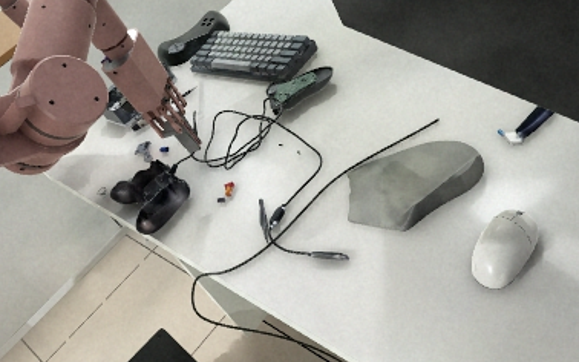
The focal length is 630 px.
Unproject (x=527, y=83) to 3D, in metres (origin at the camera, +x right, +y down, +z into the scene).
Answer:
(0.234, -0.095, 0.596)

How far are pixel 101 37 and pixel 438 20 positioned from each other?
0.427 m

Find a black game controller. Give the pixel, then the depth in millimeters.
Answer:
(172, 194), 1030 millimeters

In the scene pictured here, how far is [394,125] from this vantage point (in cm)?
96.0

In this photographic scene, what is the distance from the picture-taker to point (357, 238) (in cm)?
83.3

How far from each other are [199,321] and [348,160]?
116.1cm

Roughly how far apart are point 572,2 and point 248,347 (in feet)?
4.925

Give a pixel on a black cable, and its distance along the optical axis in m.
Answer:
(273, 218), 0.917 m

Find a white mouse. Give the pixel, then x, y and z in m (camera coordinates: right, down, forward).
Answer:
[509, 250], at (0.242, 0.077, 0.678)

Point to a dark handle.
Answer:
[518,140]

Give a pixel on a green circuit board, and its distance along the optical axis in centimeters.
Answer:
[291,95], 111.5 centimeters

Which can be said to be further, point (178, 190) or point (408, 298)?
point (178, 190)

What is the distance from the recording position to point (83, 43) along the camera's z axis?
675mm

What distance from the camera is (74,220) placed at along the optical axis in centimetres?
229.6

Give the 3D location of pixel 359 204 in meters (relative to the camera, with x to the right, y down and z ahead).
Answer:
(0.097, 0.033, 0.869)

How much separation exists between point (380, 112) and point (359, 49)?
208 mm

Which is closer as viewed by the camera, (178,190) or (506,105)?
(506,105)

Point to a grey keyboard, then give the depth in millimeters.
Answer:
[242, 54], 1269 millimeters

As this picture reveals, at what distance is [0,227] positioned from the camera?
2.139m

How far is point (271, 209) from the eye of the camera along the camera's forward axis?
950 millimetres

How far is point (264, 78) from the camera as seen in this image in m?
1.206

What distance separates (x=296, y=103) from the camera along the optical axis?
1.100m
